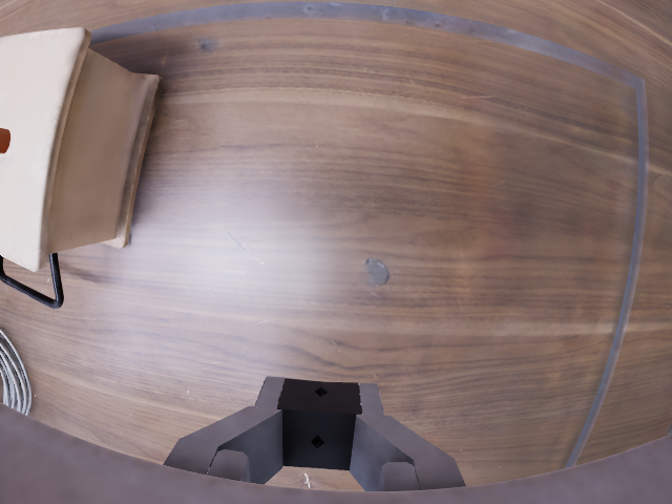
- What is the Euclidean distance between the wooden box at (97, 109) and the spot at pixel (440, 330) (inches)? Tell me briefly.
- They're about 12.2 inches apart.
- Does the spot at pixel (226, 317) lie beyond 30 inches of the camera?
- No
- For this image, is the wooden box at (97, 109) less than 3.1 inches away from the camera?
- No
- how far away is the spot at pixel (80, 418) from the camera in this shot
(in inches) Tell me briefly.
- The depth is 11.7 inches.
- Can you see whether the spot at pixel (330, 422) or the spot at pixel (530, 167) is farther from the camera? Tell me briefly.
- The spot at pixel (530, 167), I'd say.
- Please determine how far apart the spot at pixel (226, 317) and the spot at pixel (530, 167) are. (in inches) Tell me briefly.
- I get 11.1 inches.
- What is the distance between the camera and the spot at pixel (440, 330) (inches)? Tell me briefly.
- Roughly 10.8 inches.
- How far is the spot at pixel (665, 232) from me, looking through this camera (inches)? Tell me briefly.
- 10.3 inches or so.
